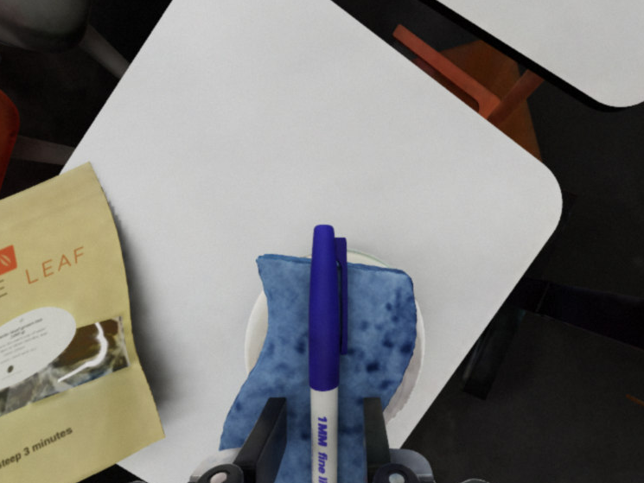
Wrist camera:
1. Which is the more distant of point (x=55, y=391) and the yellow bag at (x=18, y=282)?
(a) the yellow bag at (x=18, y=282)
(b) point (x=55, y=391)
(a)
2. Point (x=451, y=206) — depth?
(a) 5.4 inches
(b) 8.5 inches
(b)
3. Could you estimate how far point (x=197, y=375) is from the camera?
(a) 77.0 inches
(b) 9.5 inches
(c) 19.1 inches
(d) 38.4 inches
(b)
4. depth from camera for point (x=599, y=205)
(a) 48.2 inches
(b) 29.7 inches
(b)
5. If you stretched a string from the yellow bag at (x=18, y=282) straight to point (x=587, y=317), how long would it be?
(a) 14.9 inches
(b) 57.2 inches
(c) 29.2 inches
(c)
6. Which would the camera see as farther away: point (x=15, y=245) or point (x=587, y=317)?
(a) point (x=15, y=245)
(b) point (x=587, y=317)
(b)
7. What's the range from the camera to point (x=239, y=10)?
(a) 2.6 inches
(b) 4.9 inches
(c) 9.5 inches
(c)
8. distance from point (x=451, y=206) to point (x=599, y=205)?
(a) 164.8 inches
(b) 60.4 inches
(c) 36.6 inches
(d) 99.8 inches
(c)
